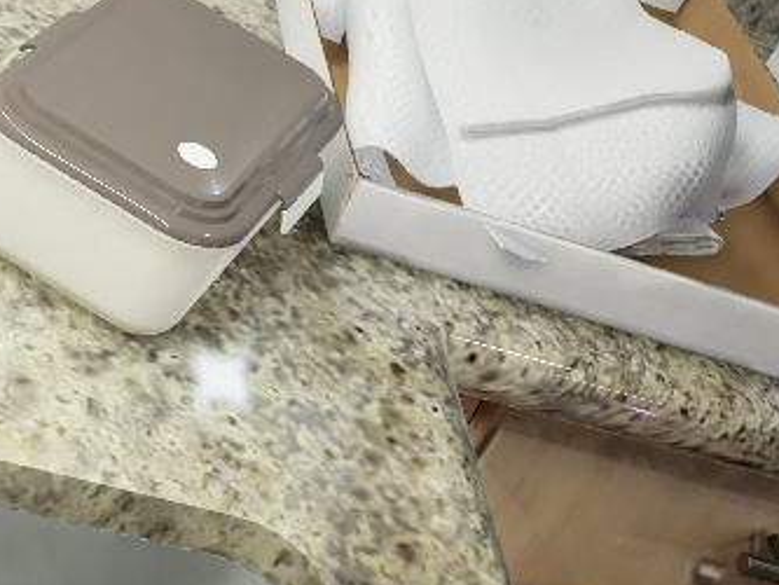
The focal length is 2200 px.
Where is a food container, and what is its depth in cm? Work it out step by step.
Position in the image: (99, 167)
Edges: (5, 68), (260, 226)
Span in pixels = √((260 − 5)² + (226 − 68)²) = 300 px
Physical span ≈ 12.6 cm
Depth = focal length × physical span / span in pixels = 2200 × 12.6 / 300 = 92.4 cm
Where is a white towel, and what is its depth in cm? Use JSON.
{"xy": [527, 132], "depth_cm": 110.4}
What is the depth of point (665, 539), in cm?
116.2
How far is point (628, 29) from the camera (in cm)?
119.1
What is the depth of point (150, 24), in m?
0.993
